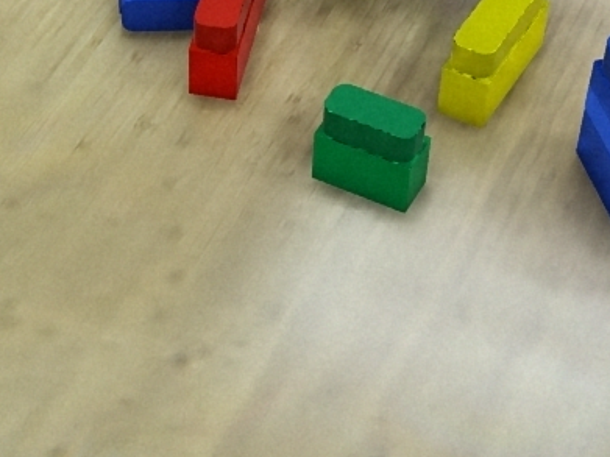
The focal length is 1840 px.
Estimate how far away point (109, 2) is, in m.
1.26
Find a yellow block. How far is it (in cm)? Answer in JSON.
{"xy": [515, 27], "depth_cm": 115.1}
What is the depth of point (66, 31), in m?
1.24
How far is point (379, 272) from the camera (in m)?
1.08
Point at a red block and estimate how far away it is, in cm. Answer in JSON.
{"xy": [228, 52], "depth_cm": 116.5}
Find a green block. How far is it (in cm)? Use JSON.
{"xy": [359, 131], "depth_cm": 109.2}
